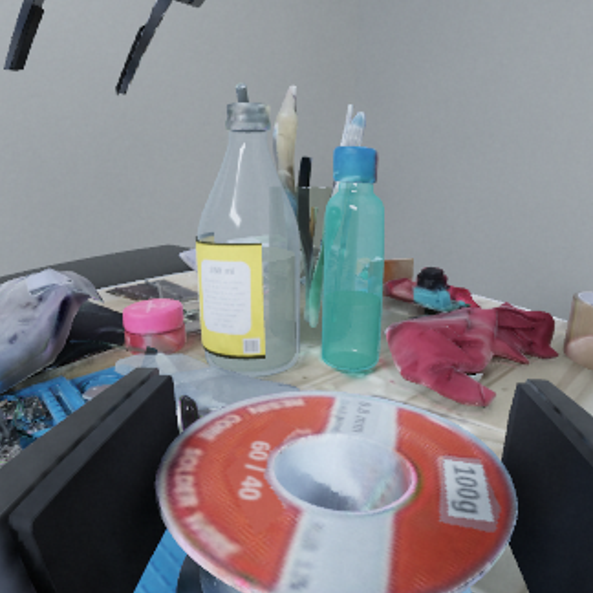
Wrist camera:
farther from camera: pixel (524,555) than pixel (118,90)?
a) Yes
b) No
b
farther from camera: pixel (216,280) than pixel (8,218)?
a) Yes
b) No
b
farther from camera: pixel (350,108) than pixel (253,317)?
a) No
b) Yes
b
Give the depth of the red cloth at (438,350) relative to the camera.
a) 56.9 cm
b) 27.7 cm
b
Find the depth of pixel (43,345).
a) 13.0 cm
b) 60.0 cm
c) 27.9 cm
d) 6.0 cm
c
